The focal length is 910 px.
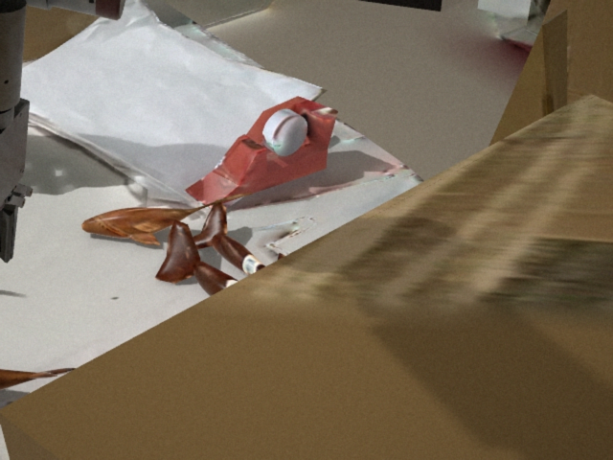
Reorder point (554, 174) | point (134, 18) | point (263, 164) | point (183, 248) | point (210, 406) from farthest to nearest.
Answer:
point (134, 18), point (263, 164), point (183, 248), point (554, 174), point (210, 406)

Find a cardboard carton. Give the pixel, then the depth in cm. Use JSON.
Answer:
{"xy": [269, 276], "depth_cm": 73.8}

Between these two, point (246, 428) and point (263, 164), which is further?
point (263, 164)

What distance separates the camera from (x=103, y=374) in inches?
25.42

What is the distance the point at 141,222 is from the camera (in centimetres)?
119.3

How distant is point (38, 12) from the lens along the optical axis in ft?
5.30

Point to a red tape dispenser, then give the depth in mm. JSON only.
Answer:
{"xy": [280, 131], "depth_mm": 1272}

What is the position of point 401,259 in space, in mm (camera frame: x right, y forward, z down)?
(78, 753, 24)

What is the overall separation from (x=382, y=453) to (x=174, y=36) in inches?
48.63

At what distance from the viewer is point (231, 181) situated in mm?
1266

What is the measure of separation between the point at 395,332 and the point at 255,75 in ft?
3.13

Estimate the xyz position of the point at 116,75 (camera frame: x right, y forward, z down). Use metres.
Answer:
(-0.327, 1.575, -0.266)

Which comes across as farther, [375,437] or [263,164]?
[263,164]

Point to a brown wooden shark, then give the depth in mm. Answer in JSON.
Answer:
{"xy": [6, 378], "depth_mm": 959}

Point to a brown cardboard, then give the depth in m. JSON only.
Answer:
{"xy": [192, 396], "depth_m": 0.625}

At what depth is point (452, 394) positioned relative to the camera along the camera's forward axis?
2.033 ft

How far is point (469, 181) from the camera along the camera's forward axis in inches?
33.68

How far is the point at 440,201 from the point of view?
827 mm

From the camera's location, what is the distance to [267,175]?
1284 millimetres

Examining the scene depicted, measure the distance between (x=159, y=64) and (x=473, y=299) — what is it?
103.3 centimetres

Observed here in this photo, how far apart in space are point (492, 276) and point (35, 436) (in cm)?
36.5
